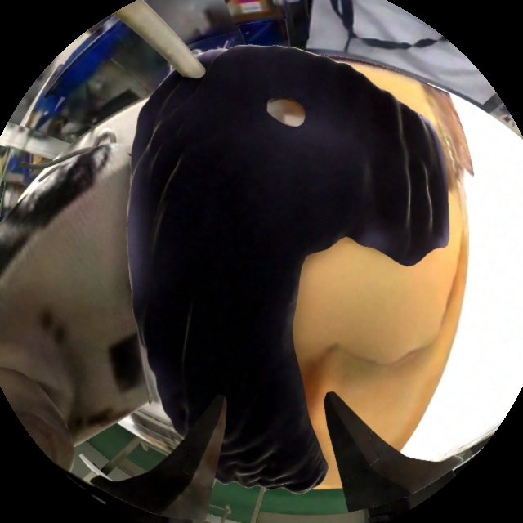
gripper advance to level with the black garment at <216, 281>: 45 millimetres.
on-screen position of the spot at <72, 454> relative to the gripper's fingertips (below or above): Below.
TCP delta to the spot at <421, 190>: Right 112 millimetres / up 117 millimetres / forward 56 millimetres.
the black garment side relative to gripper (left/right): Left.
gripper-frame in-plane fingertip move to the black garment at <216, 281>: Left 35 millimetres / up 53 millimetres.
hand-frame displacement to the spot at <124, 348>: Left 141 millimetres / down 26 millimetres / forward 54 millimetres.
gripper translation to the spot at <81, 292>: Left 147 millimetres / up 44 millimetres / forward 33 millimetres.
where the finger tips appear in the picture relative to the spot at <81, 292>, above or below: Below.
